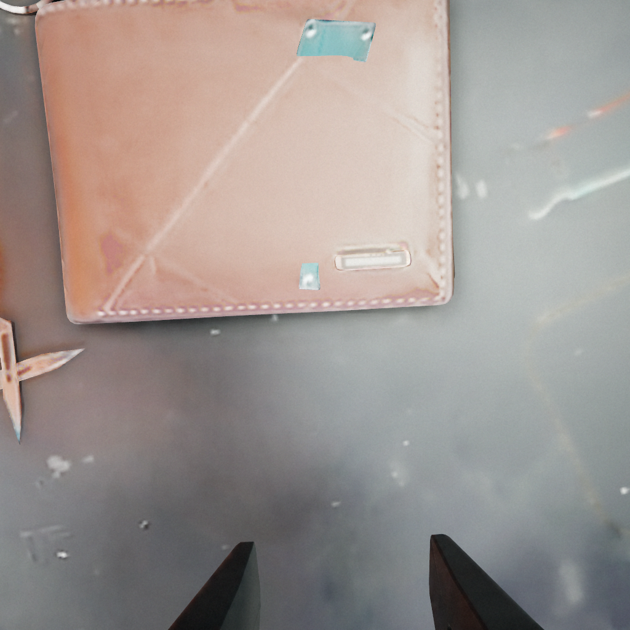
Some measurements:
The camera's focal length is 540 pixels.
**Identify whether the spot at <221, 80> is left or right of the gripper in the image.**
left

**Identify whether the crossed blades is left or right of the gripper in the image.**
left

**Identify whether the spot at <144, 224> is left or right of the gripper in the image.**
left

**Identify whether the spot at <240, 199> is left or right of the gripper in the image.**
left

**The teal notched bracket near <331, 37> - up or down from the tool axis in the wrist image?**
up

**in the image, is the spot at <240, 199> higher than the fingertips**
yes

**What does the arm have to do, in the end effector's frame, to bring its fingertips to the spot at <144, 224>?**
5.6 cm to the left, 4.9 cm up, 7.9 cm forward

